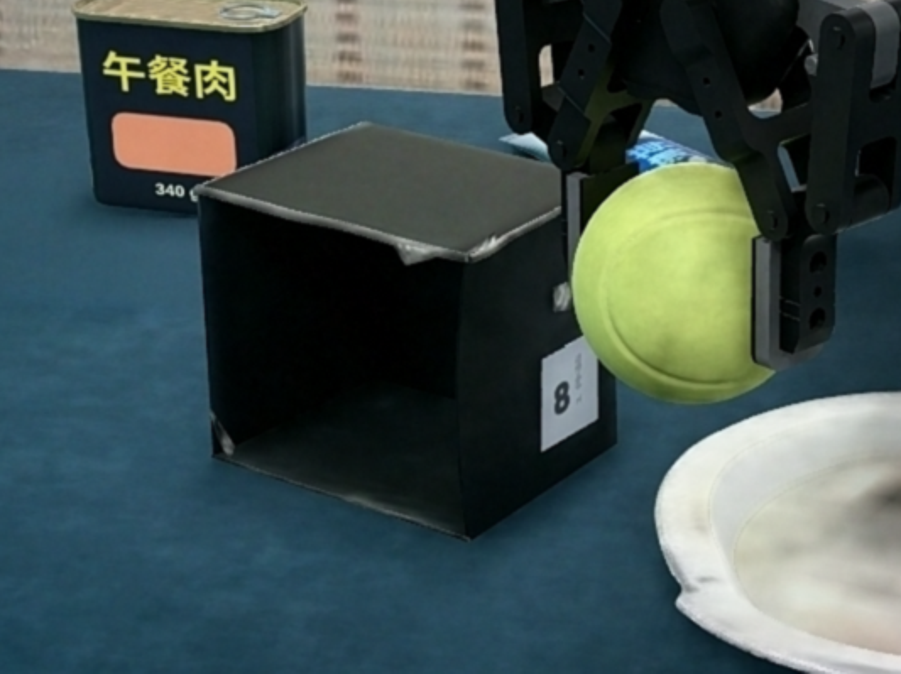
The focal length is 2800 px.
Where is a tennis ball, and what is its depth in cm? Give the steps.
Position in the image: (656, 301)
Endpoints: (655, 167), (681, 403)
Size in pixels = sqrt((681 - 655)^2 + (403 - 167)^2) = 237 px
Real size ≈ 6.5 cm
Distance = focal length * real size / size in pixels = 2800 * 6.5 / 237 = 76.8 cm
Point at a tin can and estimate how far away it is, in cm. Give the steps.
Position in the image: (152, 139)
Endpoints: (82, 98), (307, 98)
Size in pixels = 307 - 82 = 225 px
Real size ≈ 9.4 cm
Distance = focal length * real size / size in pixels = 2800 * 9.4 / 225 = 117.0 cm
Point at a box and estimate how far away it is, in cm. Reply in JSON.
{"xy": [323, 323], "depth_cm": 97.7}
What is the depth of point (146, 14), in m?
1.16
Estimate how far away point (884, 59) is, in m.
0.70
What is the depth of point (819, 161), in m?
0.71
